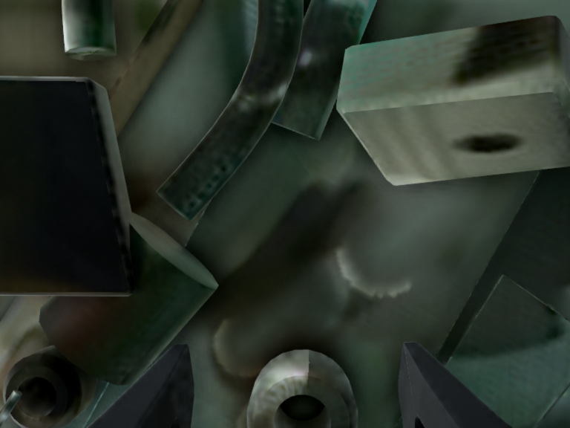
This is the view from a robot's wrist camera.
Checking: how far is the bushing at pixel <267, 391> from my camera right now?

4.3 in

Tell me the distance from the viewpoint to the pale block at pixel <416, 85>.

3.5 in

How far back from the lens is pixel <134, 235>?

4.1 in

